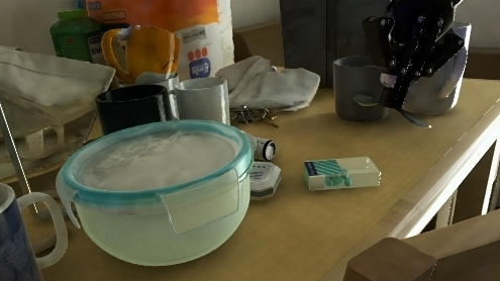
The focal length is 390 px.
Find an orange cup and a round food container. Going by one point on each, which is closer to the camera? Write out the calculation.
Orange cup: at (144, 58), depth ≈ 59.8 cm
Round food container: at (155, 162), depth ≈ 34.0 cm
Compare the depths: 34.0 < 59.8
Closer to the camera: round food container
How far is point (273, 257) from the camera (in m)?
0.323
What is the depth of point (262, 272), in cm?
30.8
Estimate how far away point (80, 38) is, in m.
0.781
